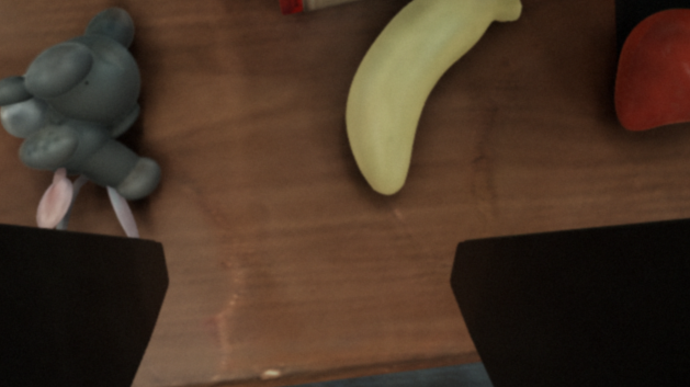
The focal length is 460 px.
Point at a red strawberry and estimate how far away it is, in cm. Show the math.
Location: (655, 91)
Edge pixels: (667, 9), (667, 123)
Size in pixels = 123 − 9 = 114 px
True size ≈ 4.0 cm
Depth = focal length × true size / size in pixels = 460 × 4.0 / 114 = 16.1 cm
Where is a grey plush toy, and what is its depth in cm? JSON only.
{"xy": [83, 129], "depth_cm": 16.5}
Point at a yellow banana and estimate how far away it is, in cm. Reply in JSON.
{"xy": [374, 97], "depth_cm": 16.3}
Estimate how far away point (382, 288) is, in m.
0.18
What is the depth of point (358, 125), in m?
0.17
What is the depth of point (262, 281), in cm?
18.2
